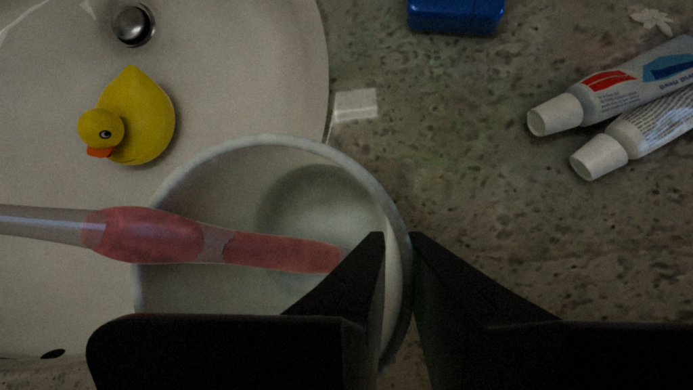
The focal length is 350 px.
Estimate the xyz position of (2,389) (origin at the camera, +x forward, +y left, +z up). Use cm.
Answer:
(22.3, 22.1, -12.5)

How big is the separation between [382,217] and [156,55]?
326 millimetres

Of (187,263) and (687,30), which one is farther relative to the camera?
(687,30)

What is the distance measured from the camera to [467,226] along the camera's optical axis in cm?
20.3

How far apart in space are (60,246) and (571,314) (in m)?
0.424

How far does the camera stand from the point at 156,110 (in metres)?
0.317

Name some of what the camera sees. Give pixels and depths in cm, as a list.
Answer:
- small white scrap (656, 17): 19.0 cm
- basin drain stopper (124, 28): 35.4 cm
- toothbrush (110, 234): 7.7 cm
- squeezed tube (677, 63): 17.7 cm
- yellow duck (138, 107): 31.2 cm

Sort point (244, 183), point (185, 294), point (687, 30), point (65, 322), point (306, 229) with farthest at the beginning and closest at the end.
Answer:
point (65, 322), point (687, 30), point (306, 229), point (244, 183), point (185, 294)

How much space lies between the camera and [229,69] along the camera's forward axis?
1.127 feet

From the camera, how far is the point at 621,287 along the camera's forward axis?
0.199 m

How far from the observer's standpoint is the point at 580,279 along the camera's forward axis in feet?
0.656

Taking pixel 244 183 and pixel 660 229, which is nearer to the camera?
pixel 244 183

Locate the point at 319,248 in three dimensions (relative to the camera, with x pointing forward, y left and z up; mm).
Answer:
(137, 10, -21)

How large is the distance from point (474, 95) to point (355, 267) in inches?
6.27

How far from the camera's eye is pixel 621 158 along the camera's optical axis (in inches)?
6.94

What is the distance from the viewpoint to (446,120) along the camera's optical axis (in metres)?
0.202

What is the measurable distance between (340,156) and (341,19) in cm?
14.9

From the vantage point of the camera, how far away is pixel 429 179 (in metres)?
0.203
